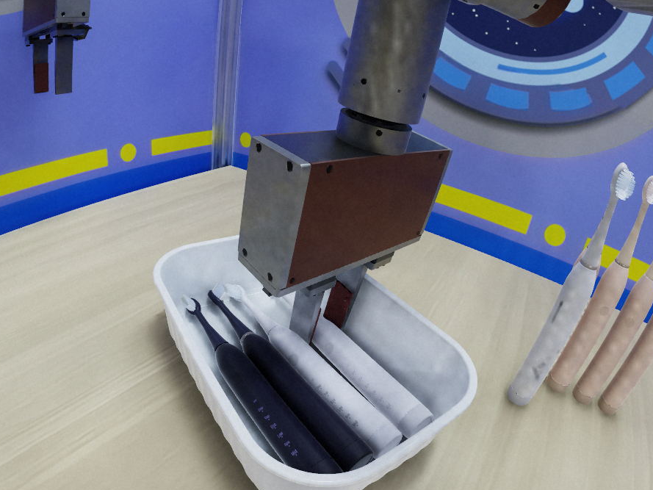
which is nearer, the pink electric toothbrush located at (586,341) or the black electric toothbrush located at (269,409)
The black electric toothbrush.

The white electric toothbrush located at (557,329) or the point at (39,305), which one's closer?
The white electric toothbrush located at (557,329).

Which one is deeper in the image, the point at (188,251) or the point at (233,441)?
The point at (188,251).

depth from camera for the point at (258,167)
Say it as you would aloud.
One hundred ninety-nine millimetres.

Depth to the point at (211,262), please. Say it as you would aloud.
Three hundred thirty-four millimetres.

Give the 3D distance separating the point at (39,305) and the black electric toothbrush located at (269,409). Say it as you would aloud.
Two hundred sixty-six millimetres.

